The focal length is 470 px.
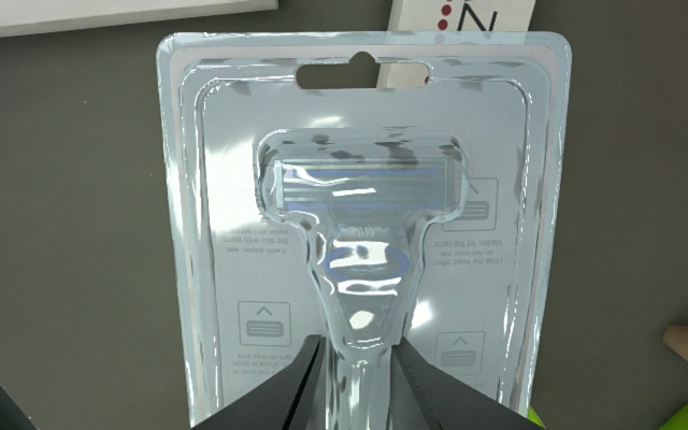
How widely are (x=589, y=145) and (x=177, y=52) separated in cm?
22.7

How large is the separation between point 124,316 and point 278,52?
0.213 metres

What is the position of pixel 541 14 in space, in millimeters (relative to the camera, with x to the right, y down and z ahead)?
(99, -101, 238)

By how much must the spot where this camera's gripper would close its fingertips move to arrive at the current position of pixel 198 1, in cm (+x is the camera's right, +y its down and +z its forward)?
(-6.4, -13.6, 5.4)

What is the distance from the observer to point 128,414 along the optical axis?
0.964ft

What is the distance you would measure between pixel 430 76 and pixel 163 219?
7.25 inches

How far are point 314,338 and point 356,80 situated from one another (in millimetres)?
151

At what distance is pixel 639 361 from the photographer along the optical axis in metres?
0.312

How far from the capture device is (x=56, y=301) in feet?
0.874

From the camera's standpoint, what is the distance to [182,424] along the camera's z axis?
11.78 inches

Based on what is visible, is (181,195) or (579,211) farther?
(579,211)

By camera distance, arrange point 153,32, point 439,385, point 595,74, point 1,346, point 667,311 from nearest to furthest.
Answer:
1. point 439,385
2. point 153,32
3. point 595,74
4. point 1,346
5. point 667,311

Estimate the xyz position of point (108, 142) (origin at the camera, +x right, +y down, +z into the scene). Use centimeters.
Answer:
(-12.0, -3.7, 24.1)

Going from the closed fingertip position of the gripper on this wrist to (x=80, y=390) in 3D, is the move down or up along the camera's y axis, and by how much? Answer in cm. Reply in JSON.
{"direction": "down", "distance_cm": 5.6}

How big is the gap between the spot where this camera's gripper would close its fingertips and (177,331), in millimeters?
175

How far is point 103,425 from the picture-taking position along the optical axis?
0.295 meters

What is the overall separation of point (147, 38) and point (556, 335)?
0.289 metres

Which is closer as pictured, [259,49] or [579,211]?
[259,49]

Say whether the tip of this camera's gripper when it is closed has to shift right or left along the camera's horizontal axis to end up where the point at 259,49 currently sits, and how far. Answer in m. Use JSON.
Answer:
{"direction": "left", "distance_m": 0.026}

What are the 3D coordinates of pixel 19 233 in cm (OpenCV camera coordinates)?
(-17.3, 1.0, 25.3)

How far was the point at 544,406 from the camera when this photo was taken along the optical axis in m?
0.318

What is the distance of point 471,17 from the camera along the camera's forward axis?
0.658ft

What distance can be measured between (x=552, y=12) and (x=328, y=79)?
0.117 metres

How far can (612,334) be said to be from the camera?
303 millimetres

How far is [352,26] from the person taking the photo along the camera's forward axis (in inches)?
9.16

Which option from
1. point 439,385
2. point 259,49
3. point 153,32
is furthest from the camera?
point 153,32

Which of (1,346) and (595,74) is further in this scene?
(1,346)
